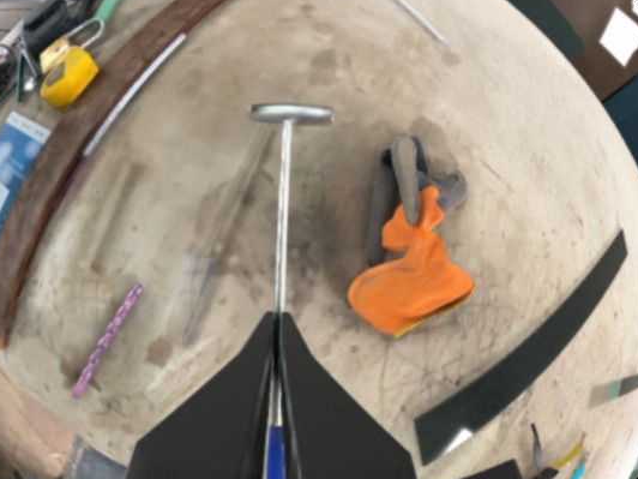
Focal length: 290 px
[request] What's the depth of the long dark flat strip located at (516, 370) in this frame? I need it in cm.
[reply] Approx. 26.3cm.
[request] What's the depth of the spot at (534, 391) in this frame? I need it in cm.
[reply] Approx. 27.3cm.
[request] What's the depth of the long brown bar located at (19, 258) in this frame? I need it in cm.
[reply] Approx. 15.2cm.
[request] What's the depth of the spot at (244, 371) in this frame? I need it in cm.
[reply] Approx. 6.2cm.
